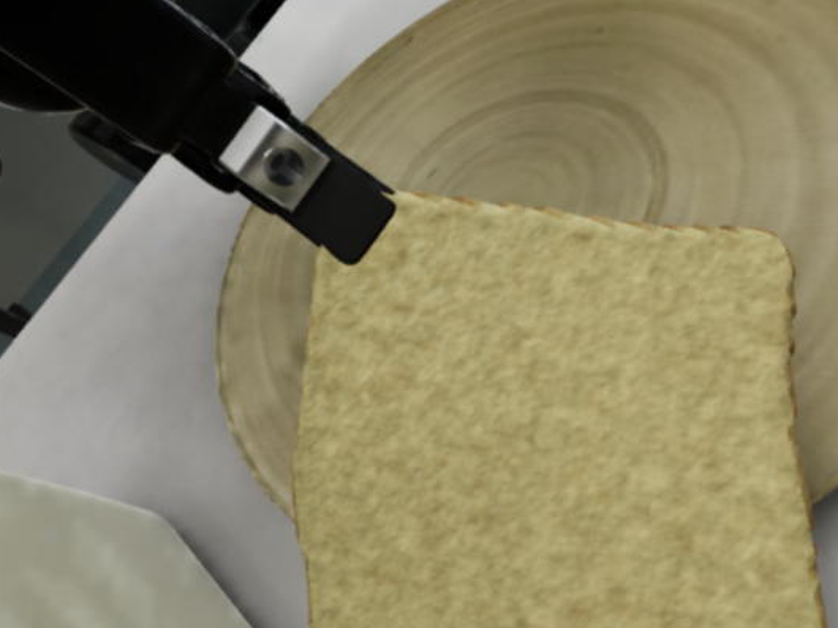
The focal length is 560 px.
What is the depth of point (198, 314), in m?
0.321
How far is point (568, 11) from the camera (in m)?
0.283
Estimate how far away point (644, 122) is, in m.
0.235
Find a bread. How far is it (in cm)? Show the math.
Location: (579, 489)
Edge pixels: (290, 460), (801, 460)
Apparent size = 801 − 290 = 511 px
Physical size ≈ 10.5 cm
Depth = focal length × physical size / apparent size = 560 × 10.5 / 511 = 11.5 cm
